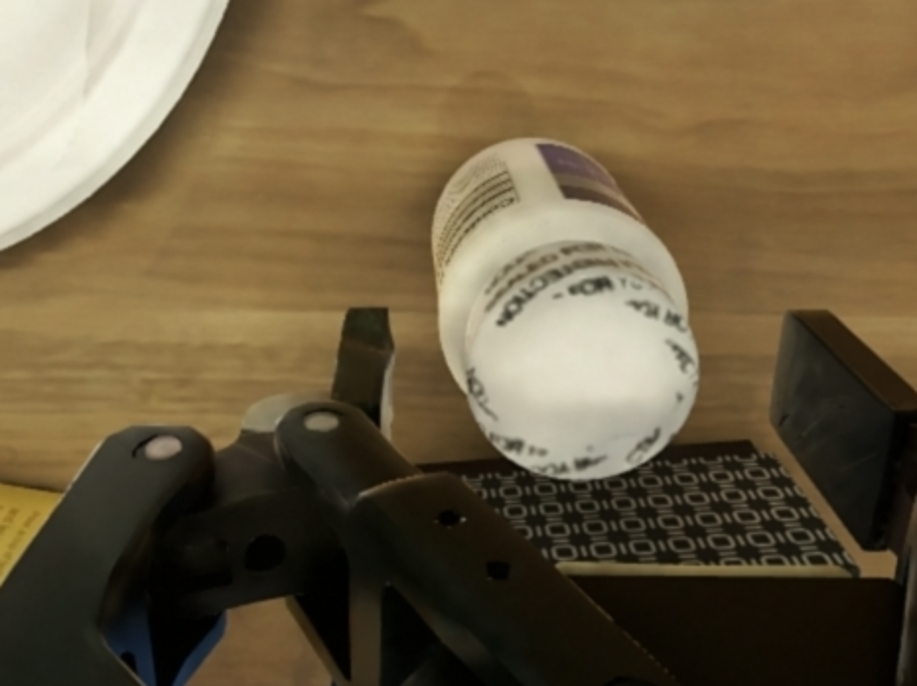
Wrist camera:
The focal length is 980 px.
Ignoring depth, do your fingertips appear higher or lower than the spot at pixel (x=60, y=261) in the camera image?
Lower.

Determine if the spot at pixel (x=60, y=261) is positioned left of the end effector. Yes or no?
Yes.

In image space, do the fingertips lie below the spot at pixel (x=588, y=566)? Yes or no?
No.

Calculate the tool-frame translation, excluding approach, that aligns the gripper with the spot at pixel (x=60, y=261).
Left 11.5 cm, then down 1.3 cm.

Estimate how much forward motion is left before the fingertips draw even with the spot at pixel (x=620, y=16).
7.4 cm.

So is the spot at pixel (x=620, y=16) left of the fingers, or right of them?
Right.

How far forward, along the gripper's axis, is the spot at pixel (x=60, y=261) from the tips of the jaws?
7.3 cm.

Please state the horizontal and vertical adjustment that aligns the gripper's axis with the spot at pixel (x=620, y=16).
Right 1.9 cm, then up 4.7 cm.

